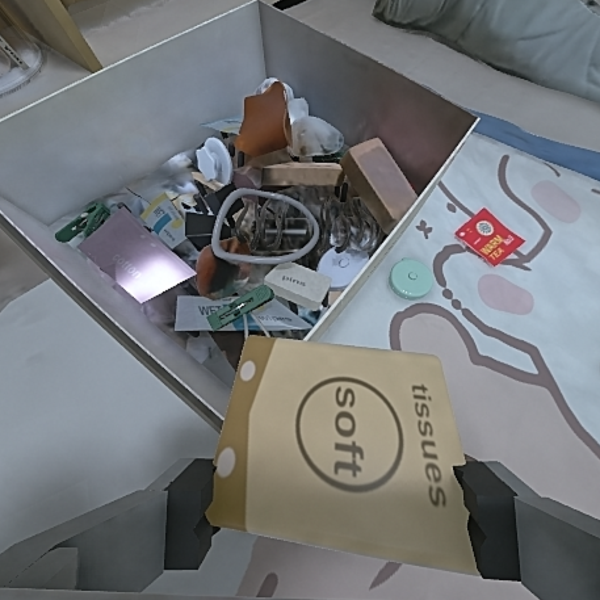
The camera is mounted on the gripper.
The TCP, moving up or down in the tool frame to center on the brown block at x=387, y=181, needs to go 18.1 cm up.
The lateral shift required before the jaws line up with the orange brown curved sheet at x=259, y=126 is 7.6 cm left.
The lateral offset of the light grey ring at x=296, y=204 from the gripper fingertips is 3.6 cm left.
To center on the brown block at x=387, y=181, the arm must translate right.
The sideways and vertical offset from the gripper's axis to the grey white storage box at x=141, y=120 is 19.2 cm left and 24.9 cm up.
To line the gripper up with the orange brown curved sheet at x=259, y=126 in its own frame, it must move 24.8 cm up.
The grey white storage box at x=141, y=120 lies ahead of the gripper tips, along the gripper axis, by 13.4 cm.
